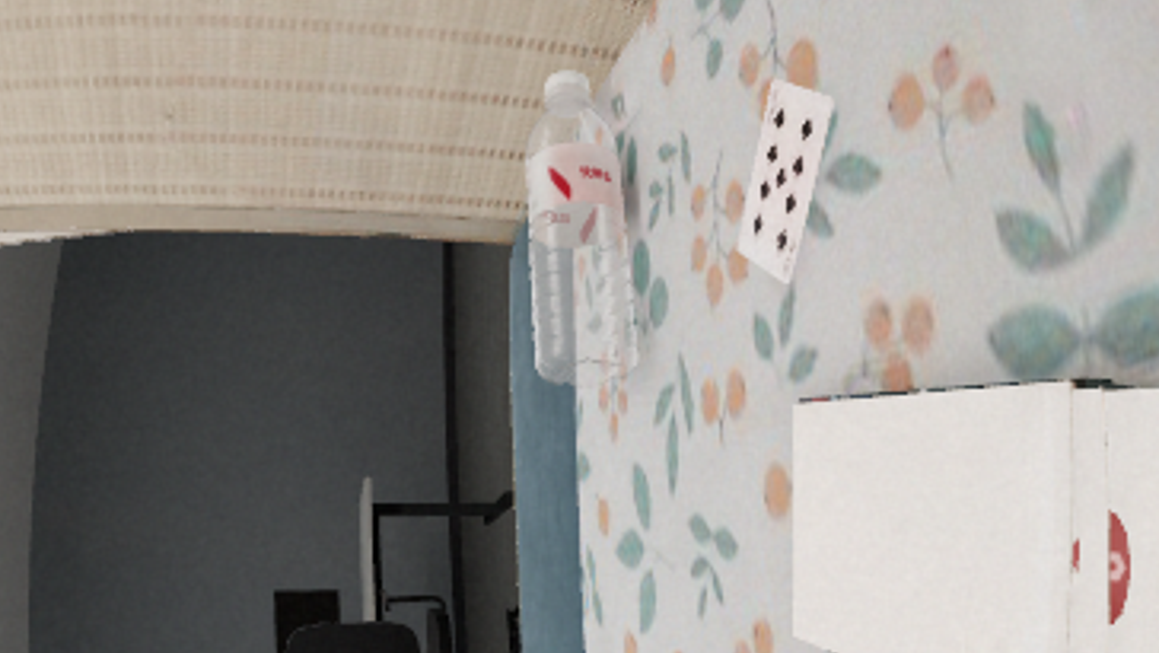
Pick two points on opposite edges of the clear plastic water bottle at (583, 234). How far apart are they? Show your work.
Real size ≈ 6.1 cm
Edges: (528, 238), (624, 232)
Size in pixels = sqrt((624 - 528)^2 + (238 - 232)^2) = 96 px
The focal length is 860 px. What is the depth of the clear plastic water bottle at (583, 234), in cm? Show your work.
Distance from the camera = focal length * real size / size in pixels = 860 * 6.1 / 96 = 54.6 cm
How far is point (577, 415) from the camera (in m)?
0.657
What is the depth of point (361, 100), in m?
0.748
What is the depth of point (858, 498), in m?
0.290
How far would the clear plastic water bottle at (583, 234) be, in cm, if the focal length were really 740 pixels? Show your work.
Distance from the camera = focal length * real size / size in pixels = 740 * 6.1 / 96 = 47.0 cm
